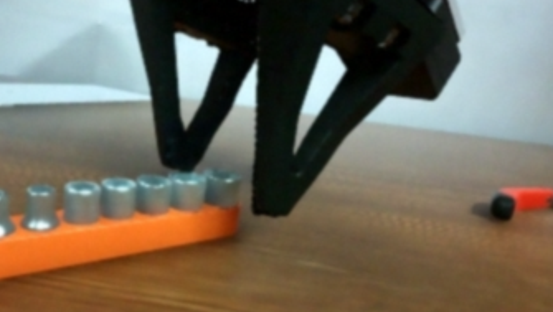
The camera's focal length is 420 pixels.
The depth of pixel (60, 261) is 11cm.
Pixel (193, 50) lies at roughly 65cm from the camera.
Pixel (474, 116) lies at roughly 73cm from the camera.
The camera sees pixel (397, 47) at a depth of 14cm.
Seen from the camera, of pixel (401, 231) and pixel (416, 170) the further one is pixel (416, 170).
